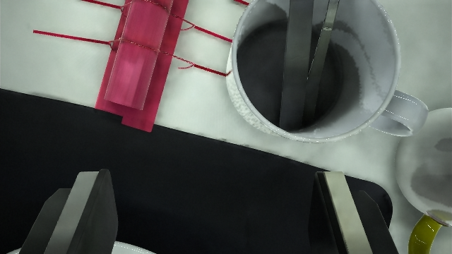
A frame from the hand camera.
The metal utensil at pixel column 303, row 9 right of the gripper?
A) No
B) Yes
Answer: B
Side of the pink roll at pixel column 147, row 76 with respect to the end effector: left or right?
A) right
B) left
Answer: B
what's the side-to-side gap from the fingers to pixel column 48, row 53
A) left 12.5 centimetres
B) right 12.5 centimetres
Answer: A
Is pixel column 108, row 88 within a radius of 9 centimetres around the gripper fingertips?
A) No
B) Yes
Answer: A
